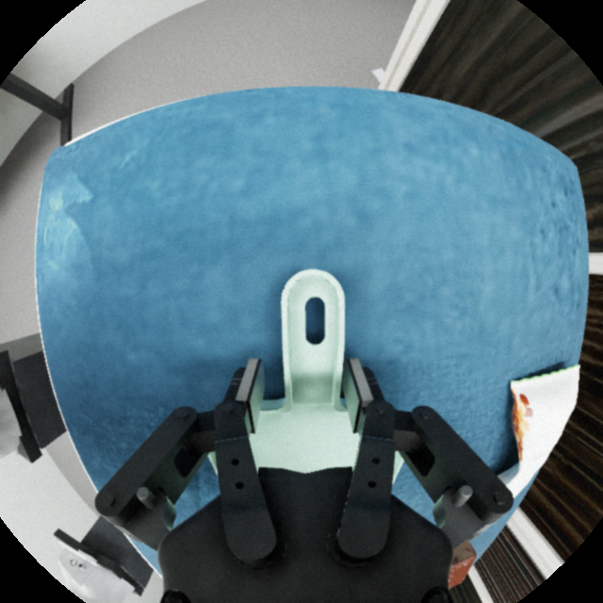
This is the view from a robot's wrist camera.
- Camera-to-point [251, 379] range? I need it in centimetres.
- 11.7 cm
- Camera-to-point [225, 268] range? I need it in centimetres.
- 15.8 cm
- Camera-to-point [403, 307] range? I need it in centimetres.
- 16.1 cm
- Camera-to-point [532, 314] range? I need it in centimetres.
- 16.1 cm
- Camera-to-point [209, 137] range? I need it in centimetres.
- 14.7 cm
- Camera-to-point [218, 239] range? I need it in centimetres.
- 15.6 cm
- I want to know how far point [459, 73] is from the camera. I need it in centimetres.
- 25.6 cm
